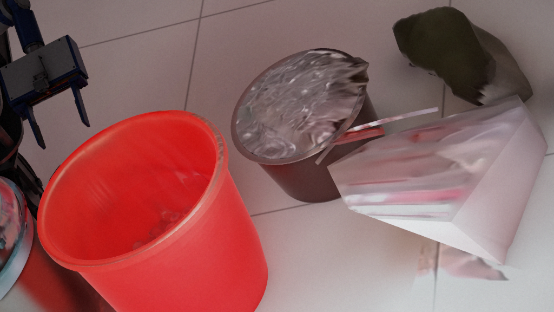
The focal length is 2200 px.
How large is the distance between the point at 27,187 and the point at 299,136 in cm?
68.2

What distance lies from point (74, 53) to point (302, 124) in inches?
17.83

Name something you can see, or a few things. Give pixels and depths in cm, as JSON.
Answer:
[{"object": "shiny angular package", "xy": [478, 170], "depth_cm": 403.0}, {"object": "red plastic bucket", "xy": [145, 200], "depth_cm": 432.4}, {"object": "dark green sack", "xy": [436, 31], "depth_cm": 428.6}]

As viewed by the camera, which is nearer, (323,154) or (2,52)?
(323,154)

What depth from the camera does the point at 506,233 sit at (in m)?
4.03

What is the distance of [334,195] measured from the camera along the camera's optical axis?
14.090ft

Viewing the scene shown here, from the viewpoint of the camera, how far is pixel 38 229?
4118 mm

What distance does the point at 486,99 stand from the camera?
4.23 m

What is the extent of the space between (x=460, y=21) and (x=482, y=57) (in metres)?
0.10

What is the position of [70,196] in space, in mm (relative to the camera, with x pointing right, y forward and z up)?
(-397, 4223, -78)

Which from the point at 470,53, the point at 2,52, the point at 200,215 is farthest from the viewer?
the point at 2,52

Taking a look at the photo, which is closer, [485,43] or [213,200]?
[213,200]

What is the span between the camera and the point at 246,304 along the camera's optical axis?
418.4 cm

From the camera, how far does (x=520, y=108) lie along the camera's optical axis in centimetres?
416.8

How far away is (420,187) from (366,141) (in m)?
0.26

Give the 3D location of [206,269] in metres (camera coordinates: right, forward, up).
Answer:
(-0.129, 4.064, -0.209)

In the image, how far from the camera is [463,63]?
4218 millimetres

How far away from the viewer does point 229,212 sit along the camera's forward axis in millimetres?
4075
